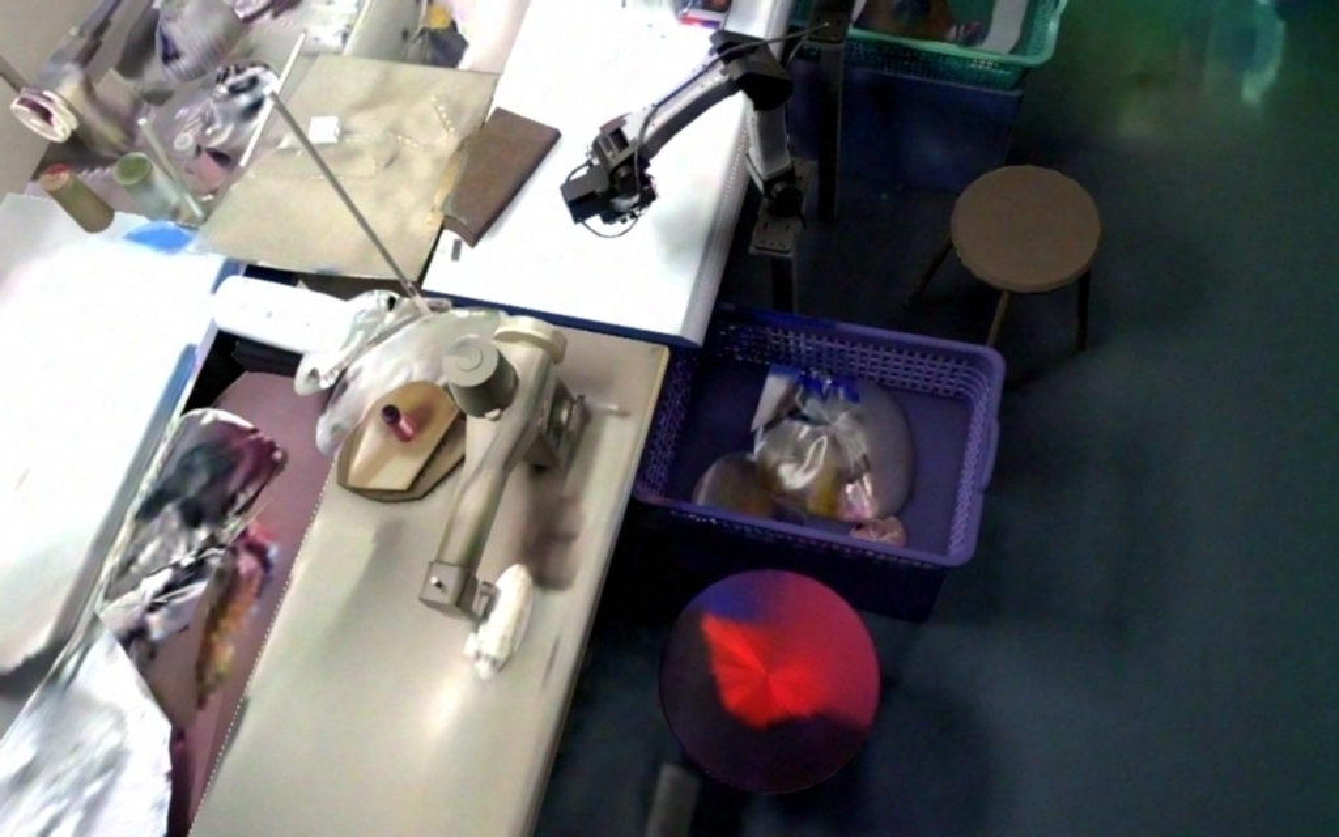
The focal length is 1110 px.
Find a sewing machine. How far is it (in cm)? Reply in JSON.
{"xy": [472, 510], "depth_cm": 166.6}
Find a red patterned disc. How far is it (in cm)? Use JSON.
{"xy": [798, 697], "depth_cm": 195.8}
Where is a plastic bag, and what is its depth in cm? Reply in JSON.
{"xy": [808, 428], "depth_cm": 216.5}
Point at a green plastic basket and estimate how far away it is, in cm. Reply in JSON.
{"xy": [999, 81], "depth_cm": 247.6}
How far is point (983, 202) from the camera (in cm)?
233.1
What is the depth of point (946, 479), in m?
2.170
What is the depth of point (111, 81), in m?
2.203
